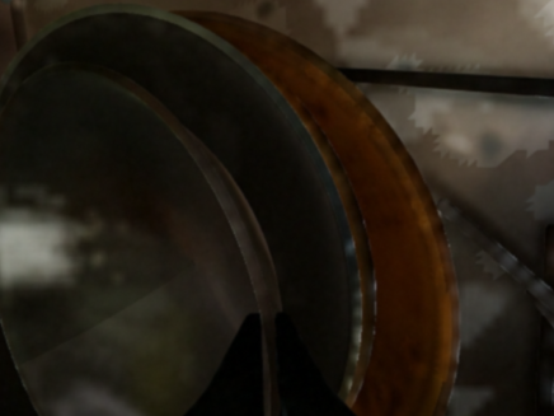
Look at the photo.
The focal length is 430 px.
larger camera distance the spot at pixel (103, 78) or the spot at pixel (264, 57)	the spot at pixel (264, 57)
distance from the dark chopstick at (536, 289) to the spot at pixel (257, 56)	131 millimetres
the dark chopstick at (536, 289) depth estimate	162 millimetres
